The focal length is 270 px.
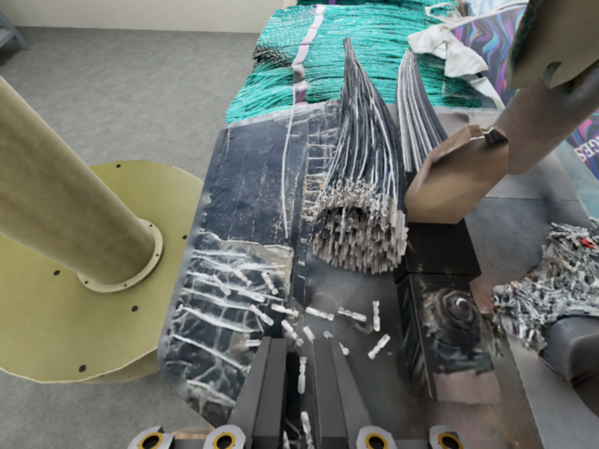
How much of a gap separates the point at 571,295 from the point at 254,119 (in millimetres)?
262

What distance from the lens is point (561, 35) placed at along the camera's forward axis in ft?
0.26

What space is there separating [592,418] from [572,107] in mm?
172

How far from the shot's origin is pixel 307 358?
0.15 meters

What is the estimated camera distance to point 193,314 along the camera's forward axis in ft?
0.51

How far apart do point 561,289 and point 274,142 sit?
0.22 m

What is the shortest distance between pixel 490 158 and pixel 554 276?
0.369ft

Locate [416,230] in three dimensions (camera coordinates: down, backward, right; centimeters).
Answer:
(0.4, -16.2, 7.1)

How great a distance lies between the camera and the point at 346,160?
0.16 m

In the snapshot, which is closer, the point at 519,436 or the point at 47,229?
the point at 519,436

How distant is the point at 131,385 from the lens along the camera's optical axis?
2.608ft

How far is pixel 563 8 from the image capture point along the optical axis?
7.4 cm

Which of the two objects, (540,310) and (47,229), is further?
(47,229)

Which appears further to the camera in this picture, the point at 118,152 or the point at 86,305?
the point at 118,152

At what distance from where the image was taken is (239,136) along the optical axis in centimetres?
23.4

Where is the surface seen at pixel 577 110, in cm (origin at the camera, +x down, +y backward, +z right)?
(-7.0, -16.3, 17.0)

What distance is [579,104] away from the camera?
0.526 feet

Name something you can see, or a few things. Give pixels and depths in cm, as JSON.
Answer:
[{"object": "dark rectangular slab", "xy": [256, 217], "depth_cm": 19.0}, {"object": "white plastic bag", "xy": [427, 42], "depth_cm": 31.9}]
